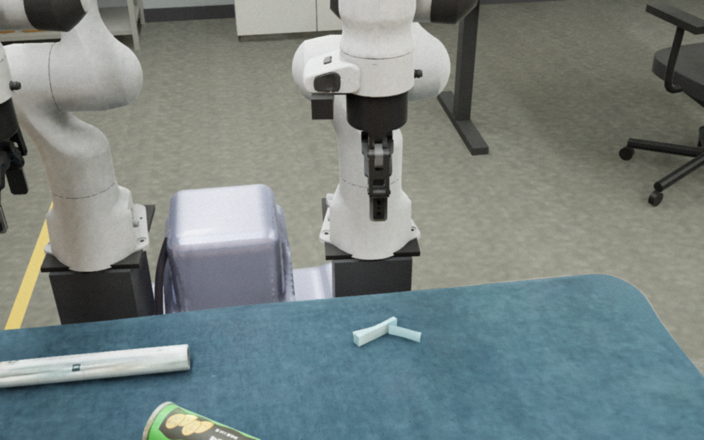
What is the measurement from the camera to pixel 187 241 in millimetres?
1431

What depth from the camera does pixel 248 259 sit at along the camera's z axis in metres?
1.459

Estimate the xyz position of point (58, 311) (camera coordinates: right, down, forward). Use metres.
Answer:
(-0.528, 0.164, 1.430)

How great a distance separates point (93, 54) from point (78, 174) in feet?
0.670

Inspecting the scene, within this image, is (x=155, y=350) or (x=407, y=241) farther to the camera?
(x=407, y=241)

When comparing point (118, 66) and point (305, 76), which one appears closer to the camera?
point (305, 76)

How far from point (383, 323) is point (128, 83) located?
1.795ft

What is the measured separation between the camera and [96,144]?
1.314m

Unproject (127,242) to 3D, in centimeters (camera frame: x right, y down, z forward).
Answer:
(-40.0, 4.0, 141.3)

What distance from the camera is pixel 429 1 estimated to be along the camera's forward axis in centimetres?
94.4

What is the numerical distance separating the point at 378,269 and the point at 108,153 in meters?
0.509

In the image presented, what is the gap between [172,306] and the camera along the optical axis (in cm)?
151.2

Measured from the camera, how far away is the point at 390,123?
0.940 metres

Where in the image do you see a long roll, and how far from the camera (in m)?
(154, 355), 1.155 m

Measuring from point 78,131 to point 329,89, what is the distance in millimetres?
575

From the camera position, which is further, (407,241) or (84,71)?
(407,241)

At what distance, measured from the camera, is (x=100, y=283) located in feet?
4.606

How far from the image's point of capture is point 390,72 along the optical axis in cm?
90.1
